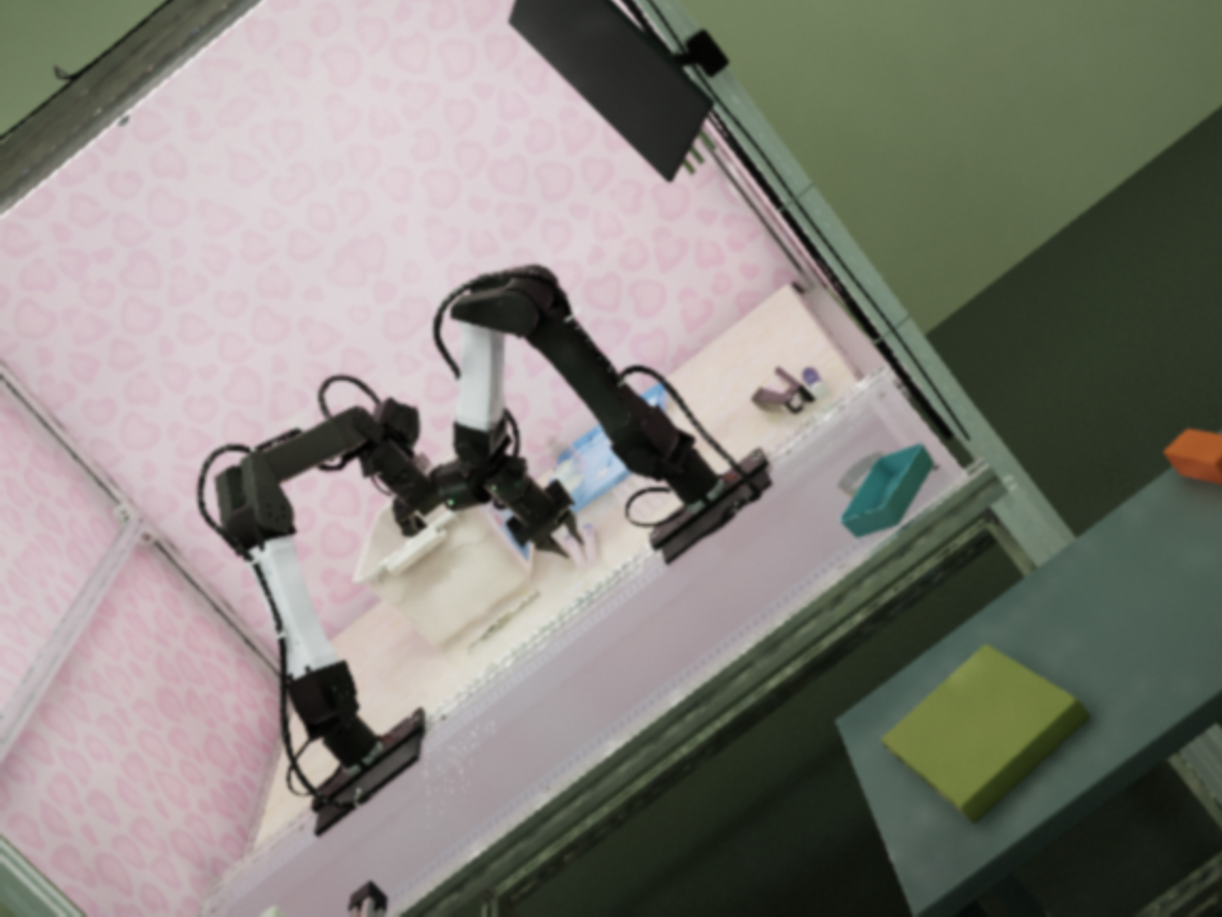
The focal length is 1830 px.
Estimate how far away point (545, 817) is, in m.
2.115
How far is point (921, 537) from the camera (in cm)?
206.8
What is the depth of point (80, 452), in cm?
321.5
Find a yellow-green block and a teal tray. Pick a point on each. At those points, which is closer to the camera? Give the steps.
Yellow-green block: at (949, 725), depth ~ 182.1 cm
Teal tray: at (885, 486), depth ~ 216.8 cm
Depths: 182.1 < 216.8
Answer: yellow-green block
